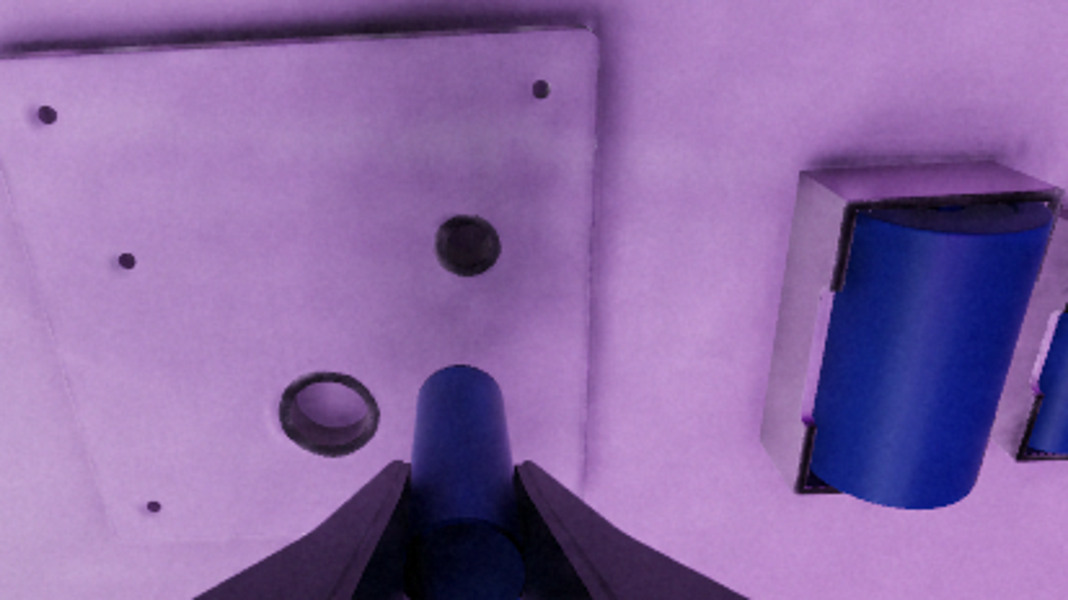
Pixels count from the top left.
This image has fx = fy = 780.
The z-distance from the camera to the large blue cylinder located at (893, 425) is 5.8 inches.
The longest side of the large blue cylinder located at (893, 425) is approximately 2.3 inches.
